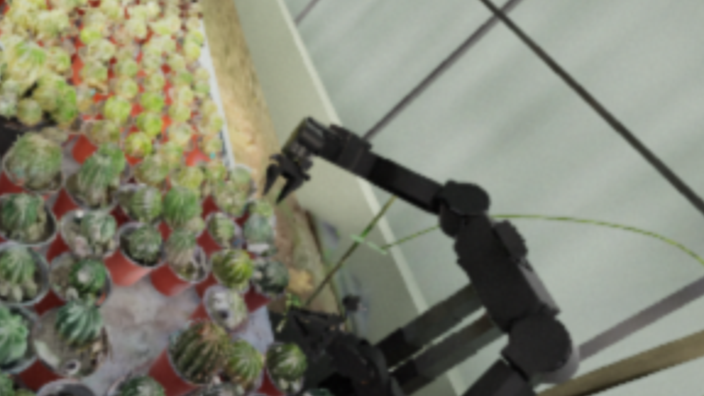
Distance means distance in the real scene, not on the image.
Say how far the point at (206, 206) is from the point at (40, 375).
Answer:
about 25.0 in
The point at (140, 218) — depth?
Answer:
about 42.5 in
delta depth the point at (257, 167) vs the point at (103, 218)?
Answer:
about 72.1 in
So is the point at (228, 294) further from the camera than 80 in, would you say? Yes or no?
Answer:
no
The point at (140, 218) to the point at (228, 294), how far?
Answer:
about 10.2 in
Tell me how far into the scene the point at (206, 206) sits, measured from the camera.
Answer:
about 52.0 in
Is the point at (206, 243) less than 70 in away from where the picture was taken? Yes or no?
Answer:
yes
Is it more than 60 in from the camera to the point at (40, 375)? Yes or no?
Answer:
no
